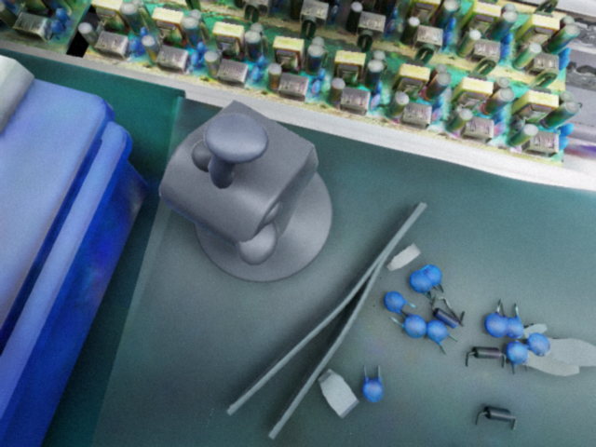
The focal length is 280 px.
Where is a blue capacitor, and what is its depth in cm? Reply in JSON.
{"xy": [433, 326], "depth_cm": 10.3}
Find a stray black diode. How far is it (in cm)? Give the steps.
Position in the image: (504, 413)
Edge pixels: (477, 414), (516, 420)
Span in the image = √((516 − 477)² + (420 − 414)²) = 39 px
Physical span ≈ 1.4 cm
Distance from the camera = focal length × physical span / span in the image = 280 × 1.4 / 39 = 10.1 cm
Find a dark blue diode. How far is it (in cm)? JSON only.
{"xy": [441, 313], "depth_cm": 10.4}
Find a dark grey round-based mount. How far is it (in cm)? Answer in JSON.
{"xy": [255, 214], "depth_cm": 6.4}
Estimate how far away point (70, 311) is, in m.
0.09
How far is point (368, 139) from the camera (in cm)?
13.4
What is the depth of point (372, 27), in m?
0.14
